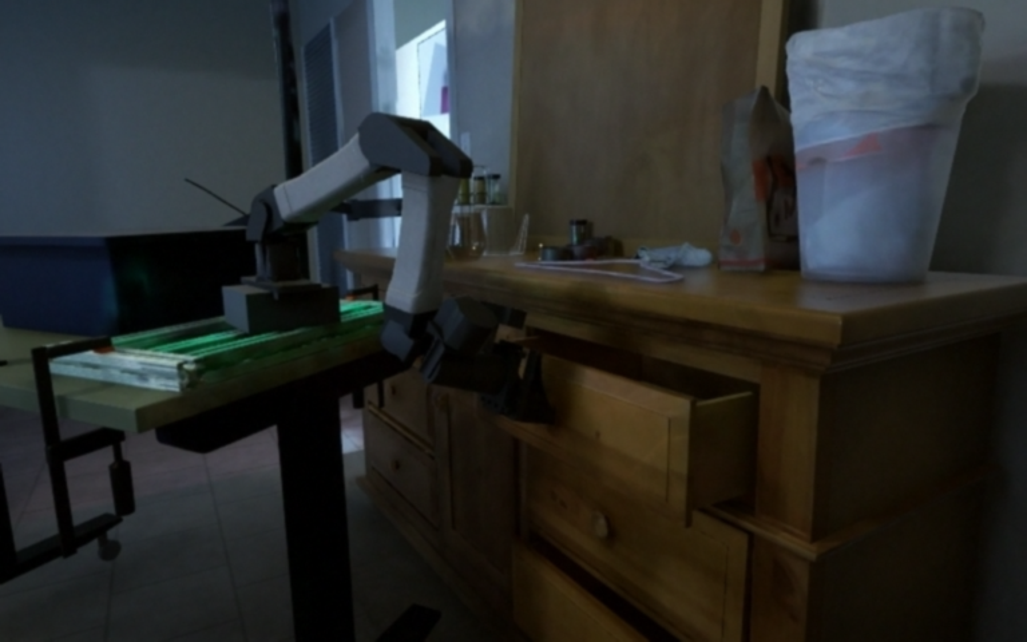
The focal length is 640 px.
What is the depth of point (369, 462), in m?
2.17
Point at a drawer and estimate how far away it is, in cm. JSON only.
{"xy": [412, 464], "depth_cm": 179.7}
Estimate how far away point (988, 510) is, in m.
0.99
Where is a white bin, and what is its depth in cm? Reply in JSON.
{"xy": [895, 125], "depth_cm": 79.4}
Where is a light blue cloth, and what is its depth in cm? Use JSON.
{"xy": [683, 256], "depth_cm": 115.3}
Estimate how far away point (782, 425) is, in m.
0.75
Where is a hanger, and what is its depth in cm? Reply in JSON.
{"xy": [677, 278], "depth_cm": 92.3}
